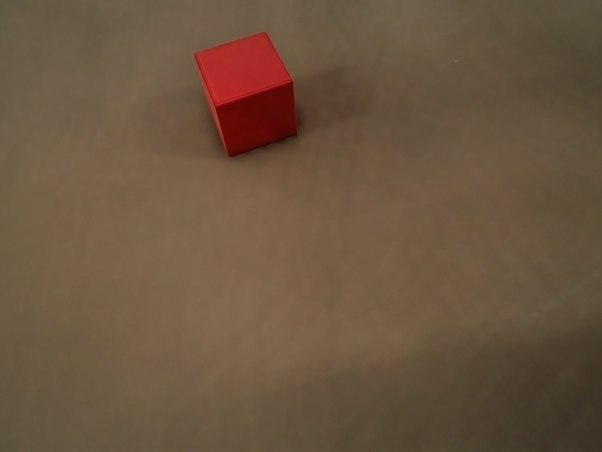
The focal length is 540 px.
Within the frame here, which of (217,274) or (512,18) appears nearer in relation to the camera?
(217,274)

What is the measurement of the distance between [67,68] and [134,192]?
5.35 inches

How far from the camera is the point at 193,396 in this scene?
275 mm

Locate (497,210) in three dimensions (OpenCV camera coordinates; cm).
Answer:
(11.9, -1.0, 32.4)

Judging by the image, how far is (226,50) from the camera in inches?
13.25

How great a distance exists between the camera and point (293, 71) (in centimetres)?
39.4

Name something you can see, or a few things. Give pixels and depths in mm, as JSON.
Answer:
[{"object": "red cube", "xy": [267, 94], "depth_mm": 321}]

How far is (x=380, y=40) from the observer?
0.407 metres

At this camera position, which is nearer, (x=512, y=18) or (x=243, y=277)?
(x=243, y=277)

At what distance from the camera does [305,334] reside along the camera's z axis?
0.948 ft

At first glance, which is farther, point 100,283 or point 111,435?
point 100,283

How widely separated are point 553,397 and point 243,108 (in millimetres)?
230

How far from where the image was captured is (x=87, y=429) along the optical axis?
0.883 feet

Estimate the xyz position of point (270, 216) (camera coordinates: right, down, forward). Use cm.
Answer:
(-1.9, -0.6, 33.0)

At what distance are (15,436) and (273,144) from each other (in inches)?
8.73

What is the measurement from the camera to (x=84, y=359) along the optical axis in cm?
28.8

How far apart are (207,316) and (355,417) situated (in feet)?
0.314

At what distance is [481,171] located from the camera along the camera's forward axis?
13.36 inches
